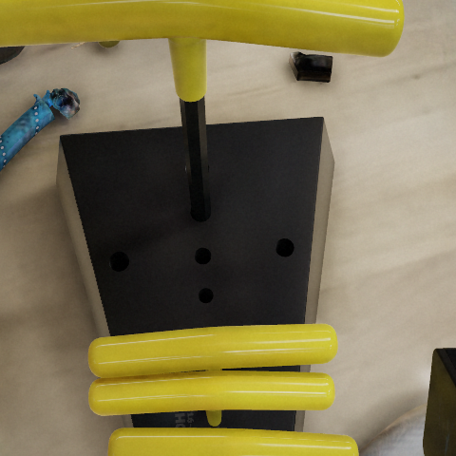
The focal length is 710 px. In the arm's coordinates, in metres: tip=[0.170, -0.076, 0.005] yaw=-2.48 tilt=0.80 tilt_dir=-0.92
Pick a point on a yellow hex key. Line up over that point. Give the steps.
Yellow hex key: at (218, 356)
Where the gripper would land: (203, 439)
Error right in the image ≈ 0.005 m
Error up in the image ≈ 0.023 m
Image right, in the arm's axes = (cos(yaw), sin(yaw)) = (cos(-2.48), sin(-2.48)) = (-0.789, -0.614)
Image up, in the arm's axes = (-sin(yaw), cos(yaw)) = (0.614, -0.789)
Move = error right · image right + error up · image up = 0.005 · (-0.789, -0.614) + 0.023 · (0.614, -0.789) = (0.010, -0.021) m
New position = tip + move = (0.170, -0.076) + (0.010, -0.021) = (0.180, -0.097) m
Distance to move = √(0.010² + (-0.021)²) = 0.023 m
Lined up before moving (within 0.02 m)? 0.023 ≥ 0.02, so no
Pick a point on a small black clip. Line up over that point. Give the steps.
Small black clip: at (303, 69)
Where the gripper would land: (203, 439)
Error right in the image ≈ 0.051 m
Error up in the image ≈ 0.228 m
Image right, in the arm's axes = (cos(yaw), sin(yaw)) = (cos(-2.48), sin(-2.48)) = (-0.789, -0.614)
Image up, in the arm's axes = (-sin(yaw), cos(yaw)) = (0.614, -0.789)
Move = error right · image right + error up · image up = 0.051 · (-0.789, -0.614) + 0.228 · (0.614, -0.789) = (0.100, -0.211) m
New position = tip + move = (0.170, -0.076) + (0.100, -0.211) = (0.270, -0.287) m
Distance to move = √(0.100² + (-0.211)²) = 0.233 m
Lined up before moving (within 0.02 m)? 0.233 ≥ 0.02, so no
